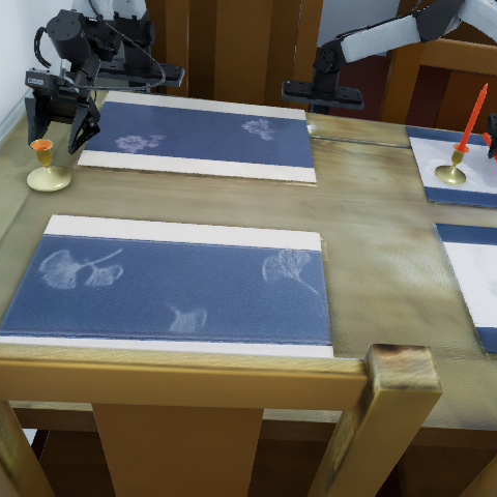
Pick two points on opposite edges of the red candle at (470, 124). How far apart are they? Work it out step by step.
Physical size ≈ 14.5 cm
Edges: (460, 151), (487, 83)
Size in the image = √((487 - 460)² + (151 - 83)²) = 73 px
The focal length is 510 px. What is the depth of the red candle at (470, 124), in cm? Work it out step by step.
Distance = focal length × physical size / size in the image = 510 × 14.5 / 73 = 101.3 cm
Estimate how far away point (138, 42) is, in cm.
119.2
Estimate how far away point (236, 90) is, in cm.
179.1
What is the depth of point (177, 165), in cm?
99.8
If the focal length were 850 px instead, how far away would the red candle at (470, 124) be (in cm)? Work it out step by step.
Distance = focal length × physical size / size in the image = 850 × 14.5 / 73 = 168.8 cm
